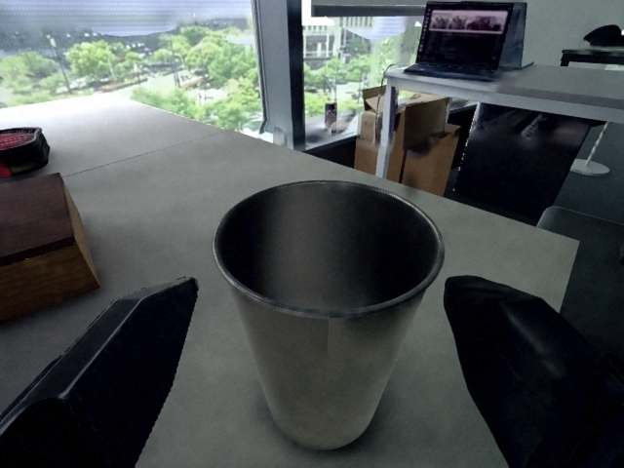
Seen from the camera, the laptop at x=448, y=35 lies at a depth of 1161 mm.
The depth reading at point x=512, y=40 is 1162 mm.
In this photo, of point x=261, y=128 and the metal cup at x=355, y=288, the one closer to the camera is the metal cup at x=355, y=288.
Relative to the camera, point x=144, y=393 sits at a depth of 68 mm.
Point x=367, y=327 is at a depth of 68 mm.
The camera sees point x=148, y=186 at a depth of 293 mm.
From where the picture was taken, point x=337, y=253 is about 124 mm away.
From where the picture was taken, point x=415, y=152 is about 1572 mm away.
